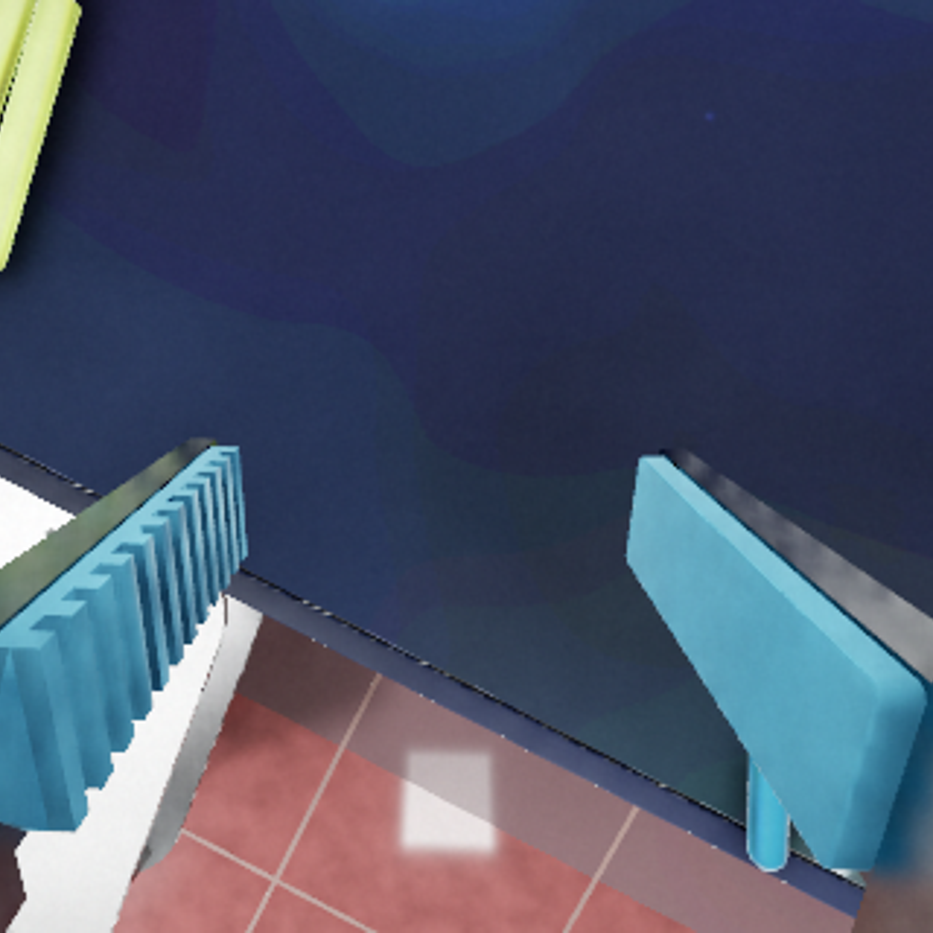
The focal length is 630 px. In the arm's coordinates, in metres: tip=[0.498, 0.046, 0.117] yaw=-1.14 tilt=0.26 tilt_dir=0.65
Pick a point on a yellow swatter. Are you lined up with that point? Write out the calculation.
Yellow swatter: at (48, 59)
Where the gripper would land: (451, 454)
Error right in the picture ≈ -0.137 m
Error up in the picture ≈ 0.127 m
Picture right, in the arm's axes = (cos(yaw), sin(yaw)) = (cos(-1.14), sin(-1.14)) = (0.418, -0.909)
Picture up, in the arm's axes = (-sin(yaw), cos(yaw)) = (0.909, 0.418)
Move = error right · picture right + error up · picture up = -0.137 · (0.418, -0.909) + 0.127 · (0.909, 0.418) = (0.058, 0.178) m
Target = tip + move = (0.498, 0.046) + (0.058, 0.178) = (0.556, 0.224) m
Length of the move = √(0.058² + 0.178²) = 0.187 m
Lined up (within 0.02 m)? 0.187 ≥ 0.02, so no
